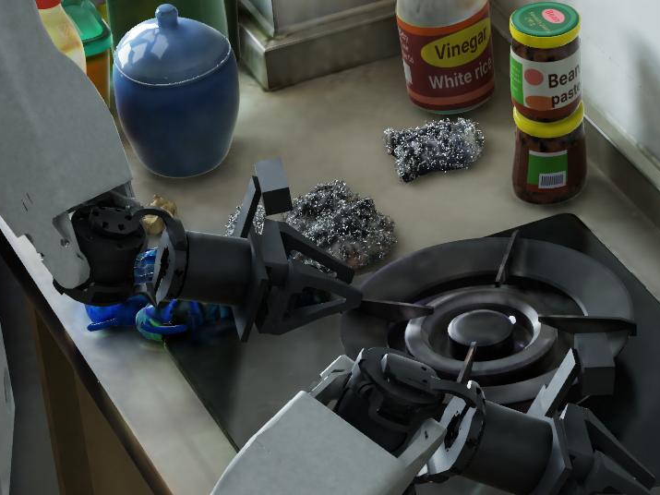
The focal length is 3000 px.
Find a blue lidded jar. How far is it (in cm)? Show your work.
Location: (204, 126)
Edges: (120, 122), (238, 108)
Size in the image = sqrt((238 - 120)**2 + (122 - 108)**2) = 119 px
Physical size ~ 11.2 cm
Depth = focal length * physical size / size in the image = 3000 * 11.2 / 119 = 282.4 cm
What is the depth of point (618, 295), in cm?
258.6
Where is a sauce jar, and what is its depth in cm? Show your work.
Location: (547, 122)
Edges: (514, 107), (584, 106)
Size in the image = sqrt((584 - 514)**2 + (107 - 106)**2) = 70 px
Physical size ~ 6.6 cm
Depth = focal length * physical size / size in the image = 3000 * 6.6 / 70 = 282.9 cm
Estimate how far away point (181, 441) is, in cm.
252.8
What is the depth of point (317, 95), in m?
2.988
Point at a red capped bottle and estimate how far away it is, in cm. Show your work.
Location: (461, 29)
Edges: (402, 58), (492, 51)
Size in the image = sqrt((492 - 402)**2 + (58 - 51)**2) = 90 px
Physical size ~ 8.9 cm
Depth = focal length * physical size / size in the image = 3000 * 8.9 / 90 = 296.7 cm
